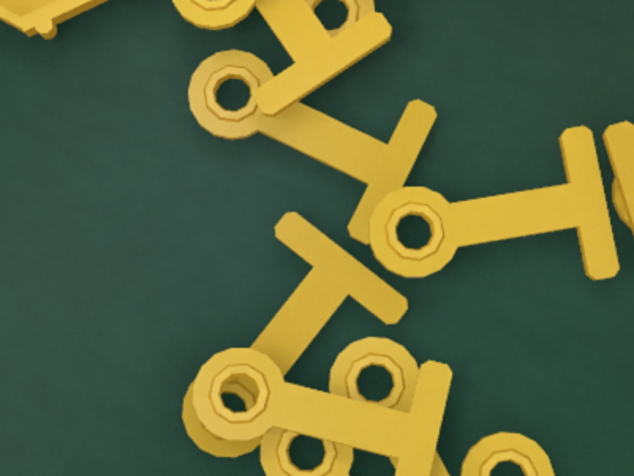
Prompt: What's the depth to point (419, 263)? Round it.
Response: 28cm

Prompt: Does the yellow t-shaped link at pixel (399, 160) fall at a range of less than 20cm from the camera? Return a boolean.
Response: false

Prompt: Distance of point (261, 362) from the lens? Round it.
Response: 27cm

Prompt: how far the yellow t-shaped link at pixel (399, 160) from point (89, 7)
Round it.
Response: 8cm

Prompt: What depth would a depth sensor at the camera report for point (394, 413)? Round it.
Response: 27cm

